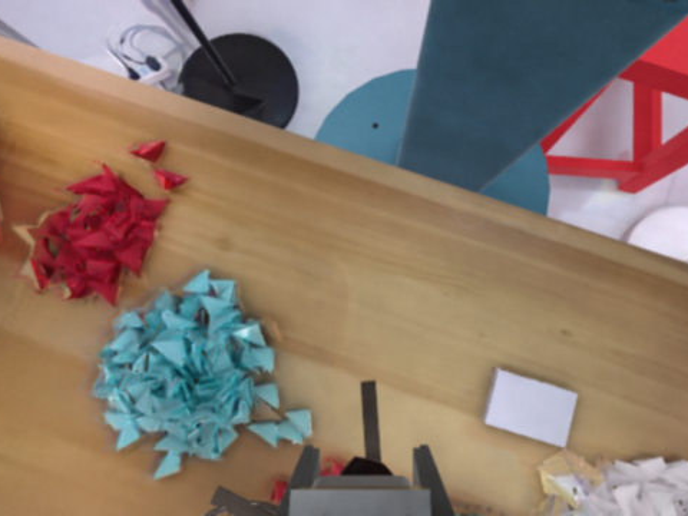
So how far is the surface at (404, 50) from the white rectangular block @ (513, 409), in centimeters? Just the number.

114.3

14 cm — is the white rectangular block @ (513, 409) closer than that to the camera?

no

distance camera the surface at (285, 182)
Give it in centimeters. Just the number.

27.9

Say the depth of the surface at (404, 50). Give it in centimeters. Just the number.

105.5

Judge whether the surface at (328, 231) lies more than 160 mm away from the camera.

yes

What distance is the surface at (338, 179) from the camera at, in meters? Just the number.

0.275

